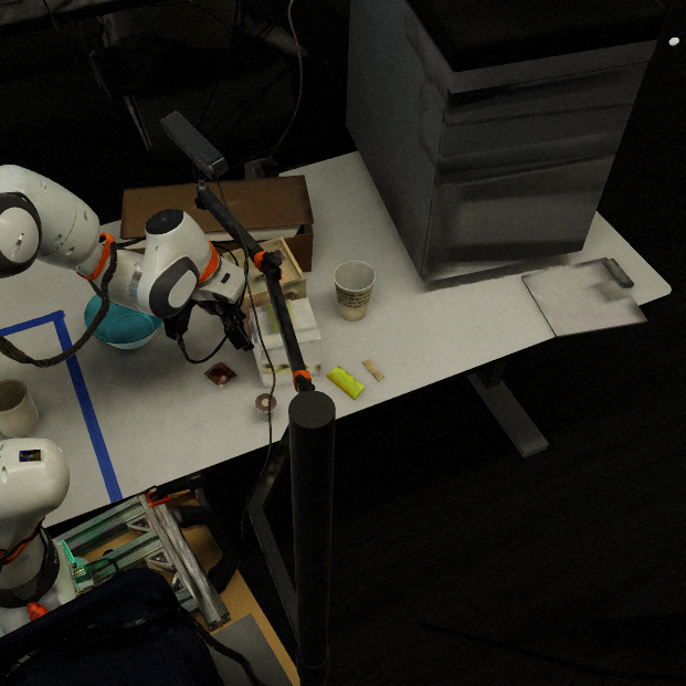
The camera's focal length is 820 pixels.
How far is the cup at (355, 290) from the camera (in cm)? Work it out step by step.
Real size: about 13.5 cm
Endpoints: (355, 260), (355, 321)
Apparent size = 321 - 260 = 61 px
Distance = focal length * real size / apparent size = 820 * 13.5 / 61 = 181.5 cm
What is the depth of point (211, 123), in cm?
266.3
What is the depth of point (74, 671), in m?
1.115
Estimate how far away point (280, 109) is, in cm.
270.3
